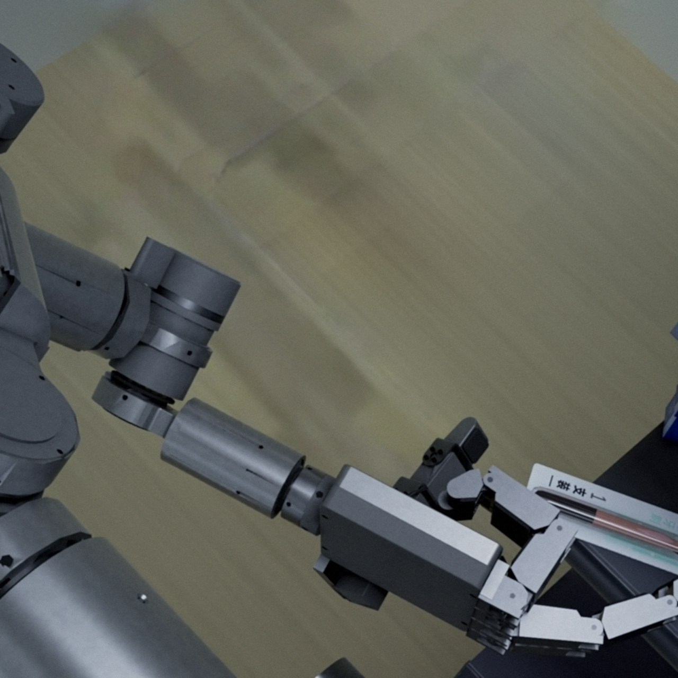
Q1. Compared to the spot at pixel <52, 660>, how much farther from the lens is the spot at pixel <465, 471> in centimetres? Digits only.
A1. 50.0

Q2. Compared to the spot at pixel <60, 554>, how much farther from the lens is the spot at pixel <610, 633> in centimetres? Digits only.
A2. 33.7

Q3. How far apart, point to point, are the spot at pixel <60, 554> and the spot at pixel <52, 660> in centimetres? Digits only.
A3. 5.3

